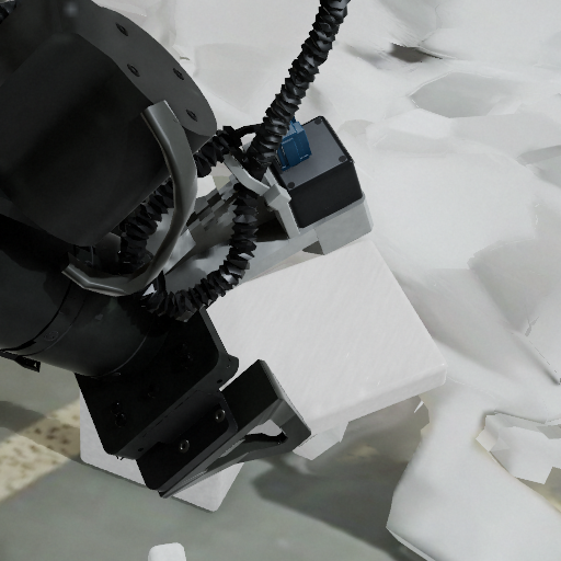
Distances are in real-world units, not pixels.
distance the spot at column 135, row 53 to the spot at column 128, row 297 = 10.1 cm.
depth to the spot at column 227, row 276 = 44.2 cm.
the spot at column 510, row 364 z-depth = 94.0 cm.
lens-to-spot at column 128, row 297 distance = 44.9 cm.
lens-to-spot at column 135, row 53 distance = 38.9 cm.
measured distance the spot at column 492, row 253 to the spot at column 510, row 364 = 8.9 cm.
